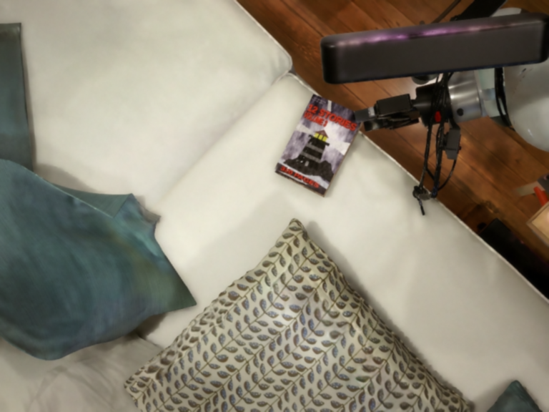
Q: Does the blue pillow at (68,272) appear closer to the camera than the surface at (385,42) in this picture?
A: no
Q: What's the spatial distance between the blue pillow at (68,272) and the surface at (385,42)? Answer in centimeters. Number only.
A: 75.9
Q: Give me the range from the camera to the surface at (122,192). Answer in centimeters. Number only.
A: 124.2
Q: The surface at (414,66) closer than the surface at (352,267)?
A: yes
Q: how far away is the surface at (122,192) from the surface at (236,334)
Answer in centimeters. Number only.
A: 41.4
